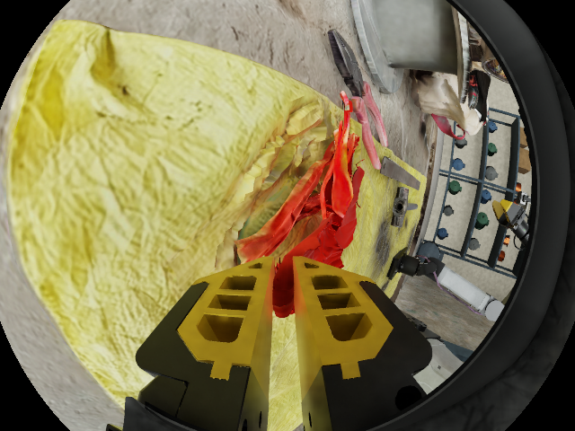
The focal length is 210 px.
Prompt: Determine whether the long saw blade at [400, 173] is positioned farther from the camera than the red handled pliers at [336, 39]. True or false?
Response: True.

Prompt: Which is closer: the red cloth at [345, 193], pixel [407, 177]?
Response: red cloth at [345, 193]

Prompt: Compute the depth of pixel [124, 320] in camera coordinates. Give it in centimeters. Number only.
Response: 7.1

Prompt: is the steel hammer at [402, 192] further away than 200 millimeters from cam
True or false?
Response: True.

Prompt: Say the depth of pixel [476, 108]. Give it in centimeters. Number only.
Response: 39.6

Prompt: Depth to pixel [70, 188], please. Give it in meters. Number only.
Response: 0.040

